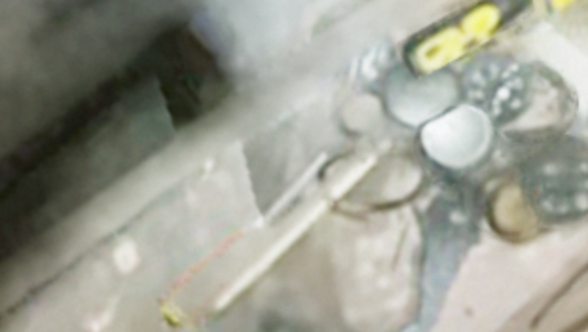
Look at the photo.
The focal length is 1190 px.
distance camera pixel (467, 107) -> 72.1 centimetres.
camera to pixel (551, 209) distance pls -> 72.9 centimetres.
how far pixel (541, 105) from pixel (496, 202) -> 6.3 centimetres.
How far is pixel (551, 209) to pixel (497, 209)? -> 3.3 centimetres.
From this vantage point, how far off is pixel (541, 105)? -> 72.2 centimetres.
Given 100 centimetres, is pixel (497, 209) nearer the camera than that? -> Yes.
